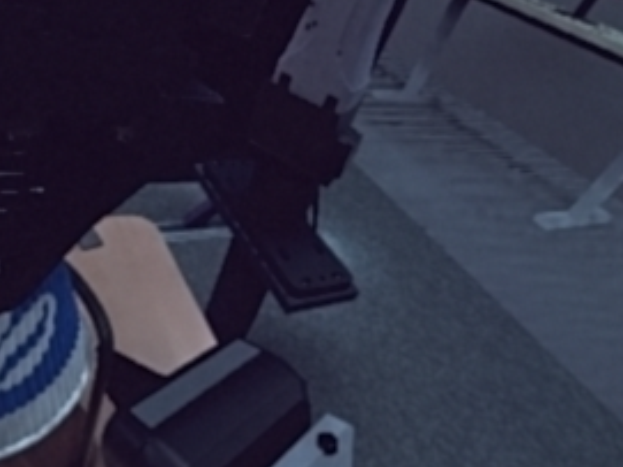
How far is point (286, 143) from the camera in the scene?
0.380 metres

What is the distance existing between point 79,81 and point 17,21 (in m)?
0.013

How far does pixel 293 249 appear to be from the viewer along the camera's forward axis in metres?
0.444

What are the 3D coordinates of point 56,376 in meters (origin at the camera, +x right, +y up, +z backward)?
(-0.088, -0.048, -0.145)

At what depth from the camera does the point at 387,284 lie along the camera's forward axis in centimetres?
155.9

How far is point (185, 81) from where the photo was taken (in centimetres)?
8.6

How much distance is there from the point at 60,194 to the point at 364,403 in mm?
1139

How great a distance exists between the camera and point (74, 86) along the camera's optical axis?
0.217 feet

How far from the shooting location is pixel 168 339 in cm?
32.9

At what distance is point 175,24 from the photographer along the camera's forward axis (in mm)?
77

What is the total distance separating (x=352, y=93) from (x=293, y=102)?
0.044m

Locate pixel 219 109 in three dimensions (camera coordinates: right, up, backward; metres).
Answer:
(-0.021, 0.026, -0.097)

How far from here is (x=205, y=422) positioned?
0.084m

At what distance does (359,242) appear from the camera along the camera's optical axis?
168.1cm

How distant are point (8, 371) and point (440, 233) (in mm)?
1918

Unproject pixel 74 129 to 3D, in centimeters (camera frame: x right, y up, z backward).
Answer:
(-4.6, 2.0, -8.2)
